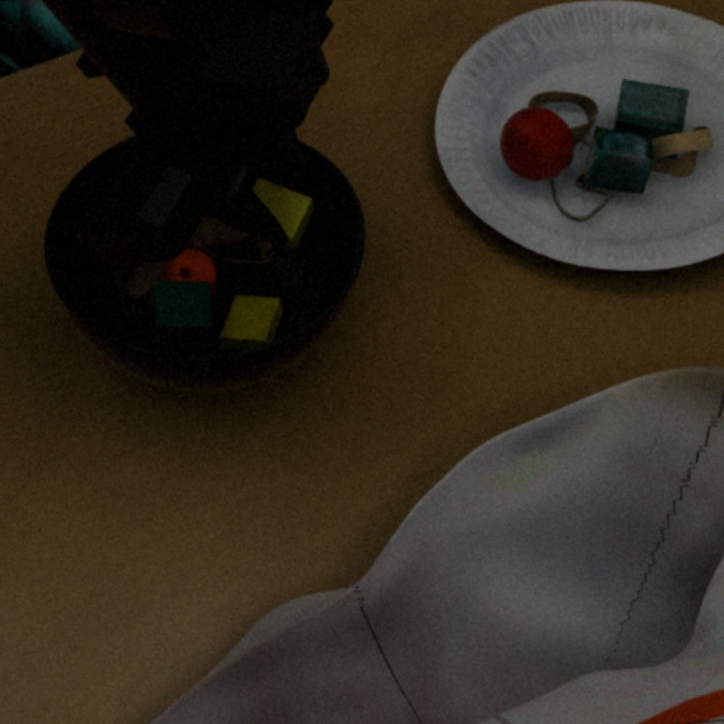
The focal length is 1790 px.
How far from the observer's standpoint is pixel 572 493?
0.840 metres

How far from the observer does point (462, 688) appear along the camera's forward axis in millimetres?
829

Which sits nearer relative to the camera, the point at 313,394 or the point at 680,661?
the point at 680,661

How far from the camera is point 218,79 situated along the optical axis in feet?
2.779

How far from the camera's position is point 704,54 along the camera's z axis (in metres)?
1.114

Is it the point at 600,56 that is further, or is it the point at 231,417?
the point at 600,56

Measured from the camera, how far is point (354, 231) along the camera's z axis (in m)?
0.974

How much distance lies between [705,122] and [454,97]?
156 mm

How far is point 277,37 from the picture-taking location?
33.67 inches

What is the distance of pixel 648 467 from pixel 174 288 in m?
0.292

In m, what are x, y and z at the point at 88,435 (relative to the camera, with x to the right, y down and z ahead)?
(-0.146, 0.039, 0.954)

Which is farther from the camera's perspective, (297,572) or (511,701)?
(297,572)

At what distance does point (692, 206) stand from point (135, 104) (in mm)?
349

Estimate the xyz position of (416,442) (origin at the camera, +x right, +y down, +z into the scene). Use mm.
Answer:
(29, 43, 949)

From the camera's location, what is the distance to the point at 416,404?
96.5cm

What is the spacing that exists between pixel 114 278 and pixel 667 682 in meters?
0.408

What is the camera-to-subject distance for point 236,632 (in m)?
0.880
